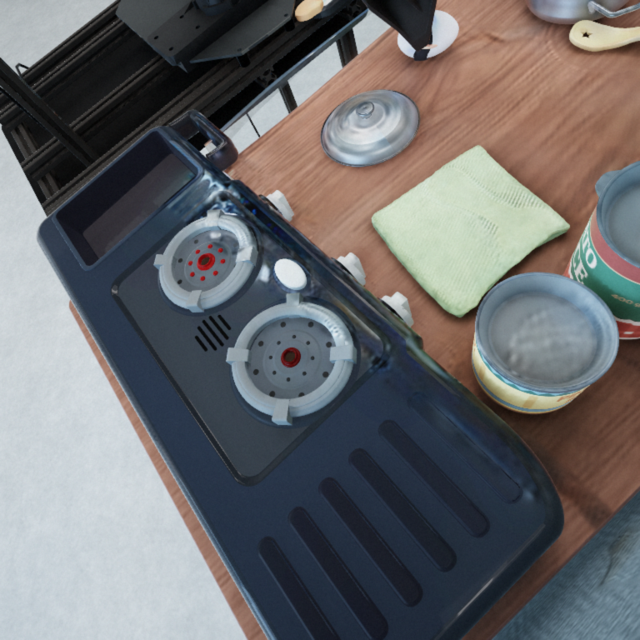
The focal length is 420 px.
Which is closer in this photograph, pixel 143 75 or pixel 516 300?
pixel 516 300

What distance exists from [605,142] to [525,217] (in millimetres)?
92

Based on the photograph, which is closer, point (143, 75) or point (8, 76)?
point (8, 76)

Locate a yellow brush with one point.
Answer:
(595,30)

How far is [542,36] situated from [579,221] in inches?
7.81

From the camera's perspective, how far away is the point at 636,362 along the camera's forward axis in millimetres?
255

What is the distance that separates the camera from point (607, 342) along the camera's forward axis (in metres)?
0.21

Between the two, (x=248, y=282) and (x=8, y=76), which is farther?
(x=8, y=76)

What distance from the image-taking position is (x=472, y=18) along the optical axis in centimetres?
40.9

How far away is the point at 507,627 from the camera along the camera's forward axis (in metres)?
0.26

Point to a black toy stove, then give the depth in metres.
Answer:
[430, 498], 0.219 metres

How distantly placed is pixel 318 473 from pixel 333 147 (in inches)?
11.10

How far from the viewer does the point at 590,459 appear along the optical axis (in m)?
0.24

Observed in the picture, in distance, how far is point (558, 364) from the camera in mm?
222

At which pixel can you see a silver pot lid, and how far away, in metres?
[390, 122], 0.368 metres

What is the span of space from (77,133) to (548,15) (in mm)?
543

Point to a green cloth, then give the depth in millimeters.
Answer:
[462,257], 304 millimeters

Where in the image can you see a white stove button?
[295, 272]

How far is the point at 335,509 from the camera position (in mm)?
228

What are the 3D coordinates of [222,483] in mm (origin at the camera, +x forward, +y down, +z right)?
(252, 98, -58)

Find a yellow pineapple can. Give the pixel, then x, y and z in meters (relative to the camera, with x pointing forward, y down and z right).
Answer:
(561, 318), at (0.231, -0.001, 0.132)

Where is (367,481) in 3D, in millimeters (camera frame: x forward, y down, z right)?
(229, 88, 26)

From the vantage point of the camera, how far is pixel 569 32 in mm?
369
